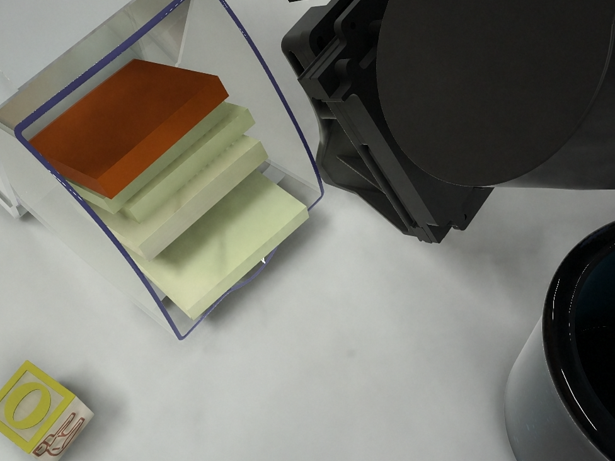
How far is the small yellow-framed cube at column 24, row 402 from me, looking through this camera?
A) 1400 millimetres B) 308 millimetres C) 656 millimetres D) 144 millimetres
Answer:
B
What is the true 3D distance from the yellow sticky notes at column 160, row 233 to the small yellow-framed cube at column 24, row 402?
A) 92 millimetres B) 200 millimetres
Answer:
A
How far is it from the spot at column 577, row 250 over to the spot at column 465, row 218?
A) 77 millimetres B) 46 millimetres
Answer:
B
